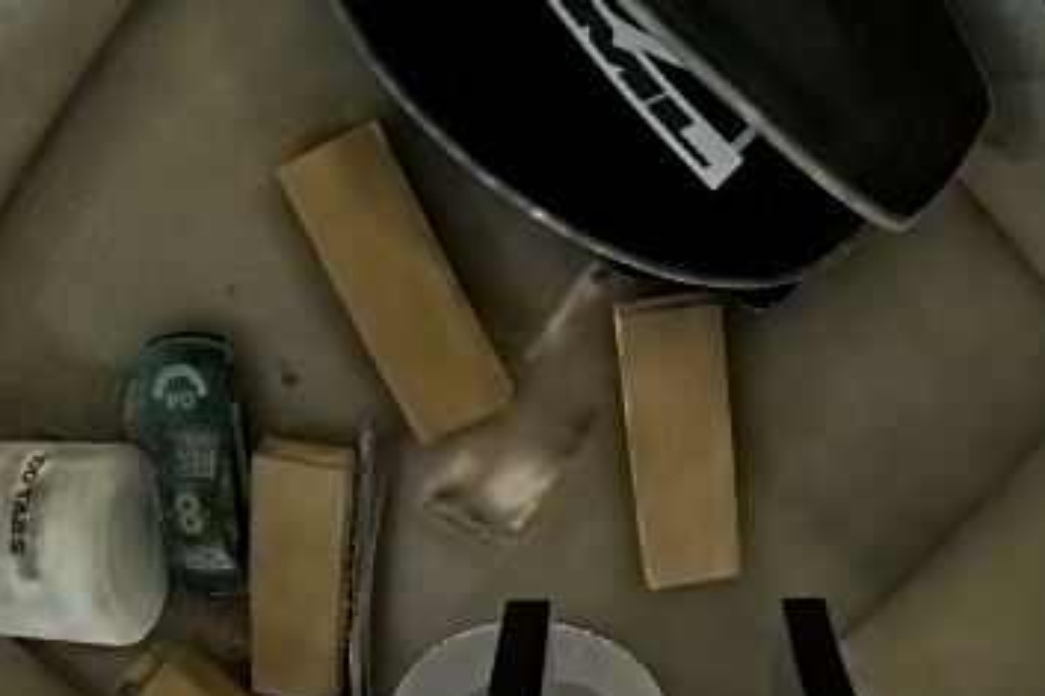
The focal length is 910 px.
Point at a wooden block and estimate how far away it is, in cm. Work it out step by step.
Pixel: (389, 270)
Endpoints: (325, 145), (467, 422)
Apparent span = √((467 - 325)² + (422 - 145)²) = 311 px
Actual span ≈ 7.5 cm
Depth = focal length × actual span / apparent span = 910 × 7.5 / 311 = 21.9 cm
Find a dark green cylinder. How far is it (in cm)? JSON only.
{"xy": [214, 555], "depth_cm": 21.8}
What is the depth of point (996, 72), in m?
0.17
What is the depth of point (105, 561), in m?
0.19
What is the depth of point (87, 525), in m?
0.18
